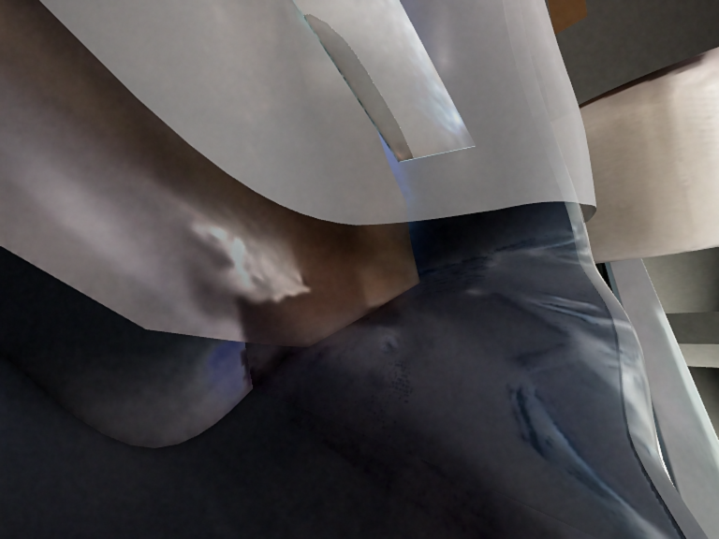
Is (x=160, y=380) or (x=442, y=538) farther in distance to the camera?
(x=160, y=380)

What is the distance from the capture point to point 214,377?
24.2 centimetres

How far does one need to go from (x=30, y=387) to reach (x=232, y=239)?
142 mm

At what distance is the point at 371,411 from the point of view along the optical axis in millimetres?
203

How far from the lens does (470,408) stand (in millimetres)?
187

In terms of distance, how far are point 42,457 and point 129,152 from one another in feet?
0.411

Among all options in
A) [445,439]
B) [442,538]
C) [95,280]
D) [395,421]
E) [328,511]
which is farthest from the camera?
[395,421]

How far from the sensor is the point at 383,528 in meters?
0.129

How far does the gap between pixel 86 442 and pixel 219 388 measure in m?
0.094

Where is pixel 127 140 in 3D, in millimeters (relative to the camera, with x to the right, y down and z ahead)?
(-96, -53, 114)

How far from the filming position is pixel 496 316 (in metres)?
0.230

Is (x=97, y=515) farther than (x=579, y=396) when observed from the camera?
No

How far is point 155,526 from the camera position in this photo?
118 millimetres

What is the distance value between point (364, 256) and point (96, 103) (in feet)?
0.670

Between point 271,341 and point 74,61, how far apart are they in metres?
0.148

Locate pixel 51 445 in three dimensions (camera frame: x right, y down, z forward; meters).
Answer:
(-0.135, 0.077, 0.120)

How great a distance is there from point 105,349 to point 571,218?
17.12 inches

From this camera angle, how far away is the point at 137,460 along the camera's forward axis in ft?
0.566

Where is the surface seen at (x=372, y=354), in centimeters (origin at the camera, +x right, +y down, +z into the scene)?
(1.2, 7.9, 25.6)

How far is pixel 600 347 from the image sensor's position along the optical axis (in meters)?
0.184

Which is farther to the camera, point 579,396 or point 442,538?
point 579,396

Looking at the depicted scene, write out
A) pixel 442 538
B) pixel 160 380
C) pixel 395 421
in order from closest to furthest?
pixel 442 538, pixel 395 421, pixel 160 380

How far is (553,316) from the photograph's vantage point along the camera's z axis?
21.2cm
